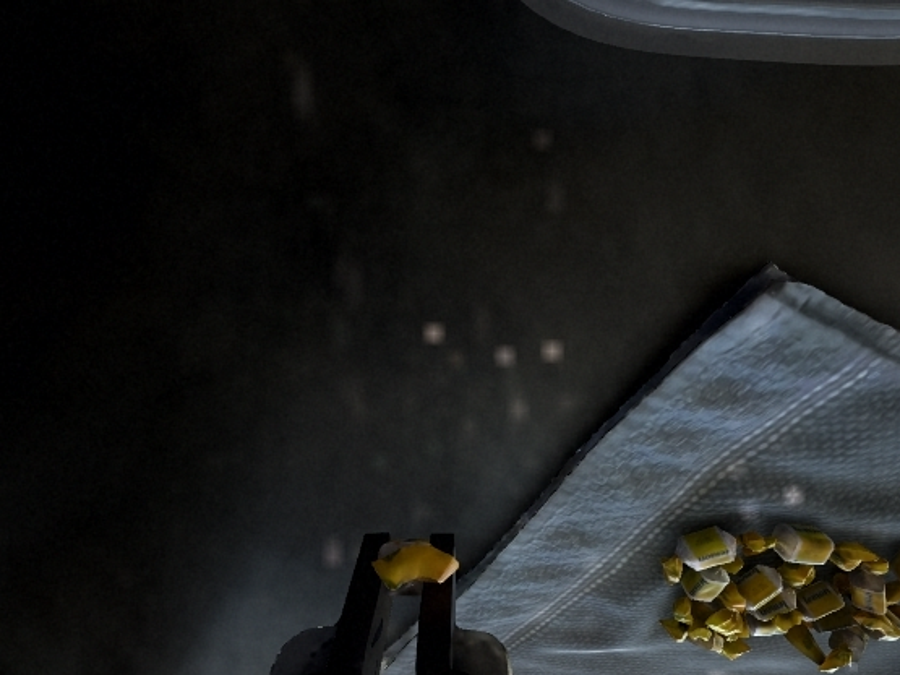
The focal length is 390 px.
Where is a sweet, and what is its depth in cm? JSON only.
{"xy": [406, 575], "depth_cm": 8.8}
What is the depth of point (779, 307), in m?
0.13
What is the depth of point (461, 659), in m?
0.08
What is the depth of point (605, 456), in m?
0.17
